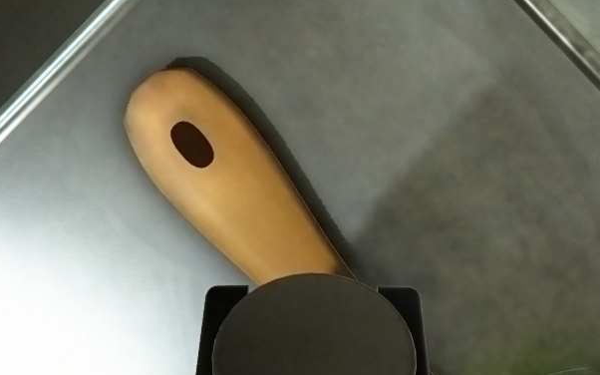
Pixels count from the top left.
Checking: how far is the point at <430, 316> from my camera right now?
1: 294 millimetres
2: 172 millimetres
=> 1
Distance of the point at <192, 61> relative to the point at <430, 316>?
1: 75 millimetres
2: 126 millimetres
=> 2
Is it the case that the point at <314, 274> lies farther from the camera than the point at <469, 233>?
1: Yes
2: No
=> 2
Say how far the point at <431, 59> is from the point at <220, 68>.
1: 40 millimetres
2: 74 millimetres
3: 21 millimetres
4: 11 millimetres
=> 2
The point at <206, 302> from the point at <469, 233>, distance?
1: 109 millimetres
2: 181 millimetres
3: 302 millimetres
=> 2
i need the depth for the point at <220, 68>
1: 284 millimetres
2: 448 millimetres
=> 1
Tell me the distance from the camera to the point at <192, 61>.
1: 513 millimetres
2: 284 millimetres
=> 2
